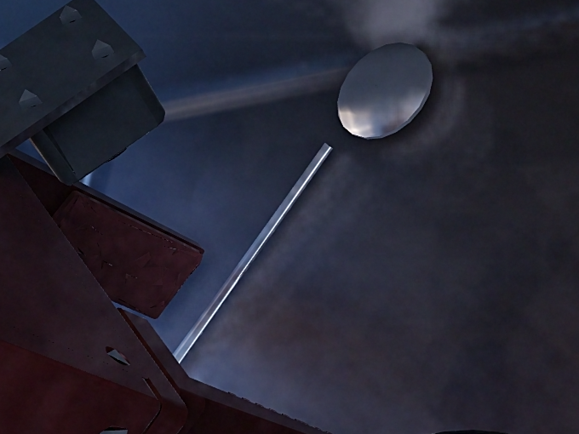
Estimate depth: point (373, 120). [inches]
13.7 inches
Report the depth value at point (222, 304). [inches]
14.5 inches
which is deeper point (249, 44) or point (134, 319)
Point (249, 44)
